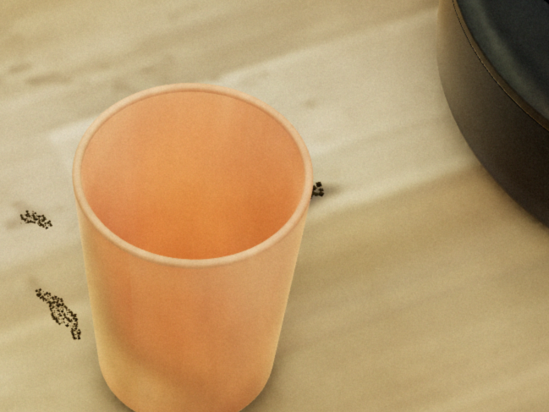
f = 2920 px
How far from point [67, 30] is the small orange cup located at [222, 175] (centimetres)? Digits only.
8.1

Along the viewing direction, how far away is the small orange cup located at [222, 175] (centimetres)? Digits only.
52.2

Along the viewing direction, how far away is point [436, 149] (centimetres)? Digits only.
57.3

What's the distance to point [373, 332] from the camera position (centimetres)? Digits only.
54.3

